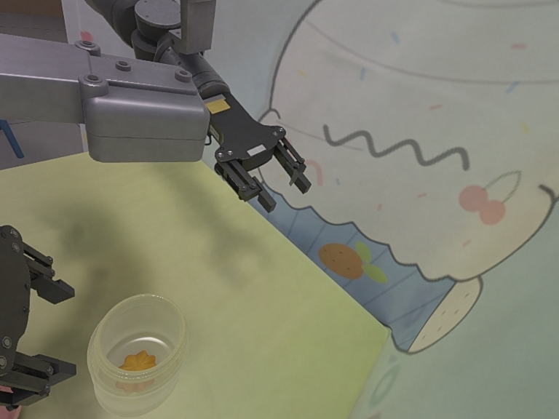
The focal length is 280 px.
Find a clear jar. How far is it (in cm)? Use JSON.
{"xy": [152, 325], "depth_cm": 32.6}
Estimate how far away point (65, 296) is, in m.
0.22
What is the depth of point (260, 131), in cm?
31.3
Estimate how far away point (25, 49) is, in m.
0.09
